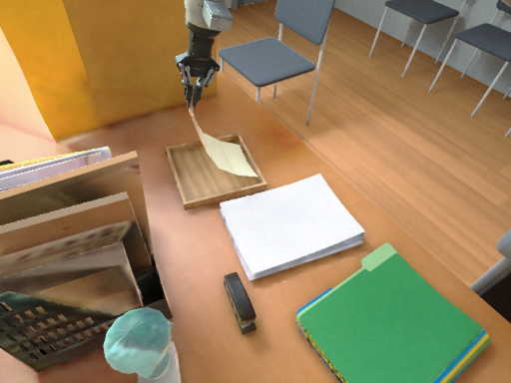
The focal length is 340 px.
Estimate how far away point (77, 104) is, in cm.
99.6
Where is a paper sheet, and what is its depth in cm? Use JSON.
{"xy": [225, 158], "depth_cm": 94.6}
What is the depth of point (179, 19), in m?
0.99
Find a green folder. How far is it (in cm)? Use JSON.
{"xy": [400, 308], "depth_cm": 72.1}
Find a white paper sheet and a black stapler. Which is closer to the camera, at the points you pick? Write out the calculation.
White paper sheet: pixel (258, 234), depth ≈ 83.5 cm
Black stapler: pixel (247, 308), depth ≈ 66.8 cm
Comparison: 66.8 < 83.5
Closer to the camera: black stapler
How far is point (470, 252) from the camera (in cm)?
178.4
